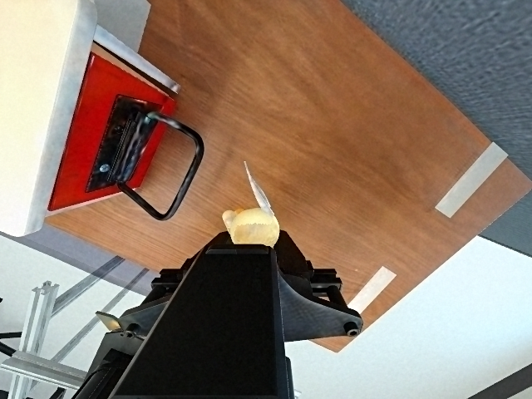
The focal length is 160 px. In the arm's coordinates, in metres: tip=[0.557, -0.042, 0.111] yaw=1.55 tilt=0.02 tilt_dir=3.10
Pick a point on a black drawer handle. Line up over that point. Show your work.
Black drawer handle: at (118, 143)
Going straight down, the gripper lands at: (258, 205)
Offset right in the image ≈ -0.115 m
Offset up in the image ≈ 0.076 m
Image right, in the arm's axes = (cos(yaw), sin(yaw)) = (cos(1.55), sin(1.55)) = (0.021, 1.000)
Image up, in the arm's axes = (-sin(yaw), cos(yaw)) = (-1.000, 0.021)
Move = offset right * image right + offset up * image up = -0.115 * (0.021, 1.000) + 0.076 * (-1.000, 0.021) = (-0.078, -0.113) m
New position = tip + move = (0.557, -0.042) + (-0.078, -0.113) = (0.479, -0.155) m
Length of the move = sqrt((-0.078)^2 + (-0.113)^2) = 0.137 m
Lined up already (within 0.02 m)? 0.137 >= 0.02, so no
